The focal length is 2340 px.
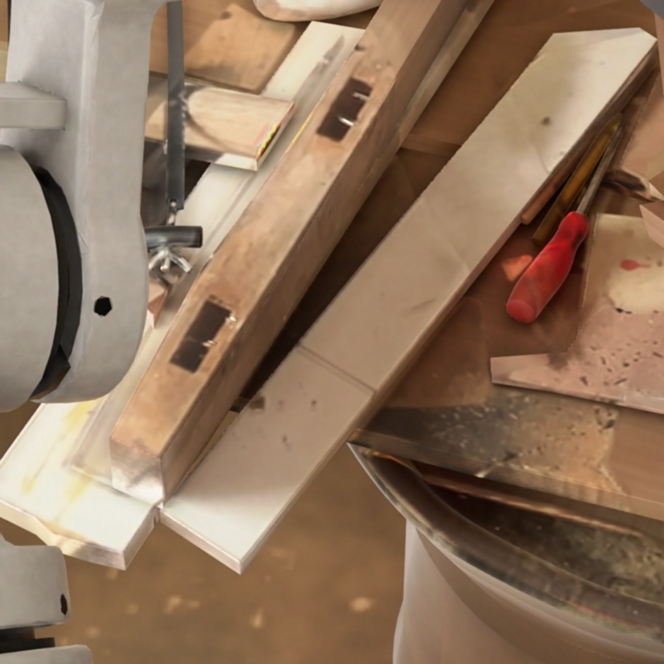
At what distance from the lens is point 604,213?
140.1 cm

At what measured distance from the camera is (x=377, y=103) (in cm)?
135.5

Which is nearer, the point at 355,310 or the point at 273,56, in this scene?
the point at 355,310

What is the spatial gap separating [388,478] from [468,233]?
0.16 metres

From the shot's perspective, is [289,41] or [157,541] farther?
[157,541]

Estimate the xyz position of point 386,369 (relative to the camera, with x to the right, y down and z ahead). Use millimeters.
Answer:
(31, 21, 1317)

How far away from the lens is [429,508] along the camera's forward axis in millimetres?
1304

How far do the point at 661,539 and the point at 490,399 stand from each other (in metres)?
0.12

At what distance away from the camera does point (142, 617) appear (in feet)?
7.61

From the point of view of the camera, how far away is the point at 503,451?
129.9 cm

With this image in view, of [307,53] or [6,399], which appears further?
[307,53]

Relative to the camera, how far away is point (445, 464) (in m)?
1.31

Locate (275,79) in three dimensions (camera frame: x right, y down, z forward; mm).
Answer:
(-34, -154, 1430)

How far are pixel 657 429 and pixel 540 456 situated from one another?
0.07 m

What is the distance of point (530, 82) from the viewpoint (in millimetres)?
1434

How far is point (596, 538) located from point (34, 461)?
318 mm

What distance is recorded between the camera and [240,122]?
4.574 ft
